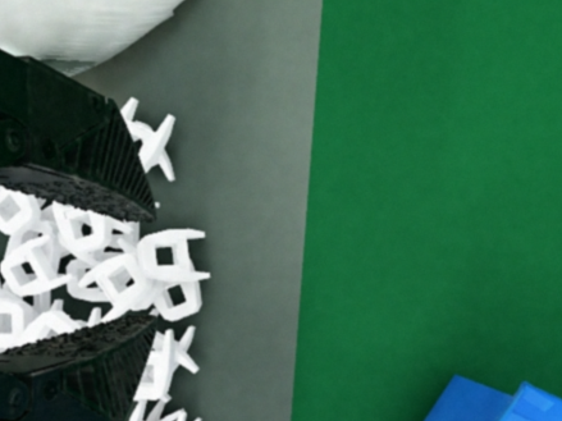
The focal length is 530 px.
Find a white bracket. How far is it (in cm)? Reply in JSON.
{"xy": [150, 256], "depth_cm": 22.3}
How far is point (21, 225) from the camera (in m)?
0.23
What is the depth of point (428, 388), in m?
0.24
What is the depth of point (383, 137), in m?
0.24
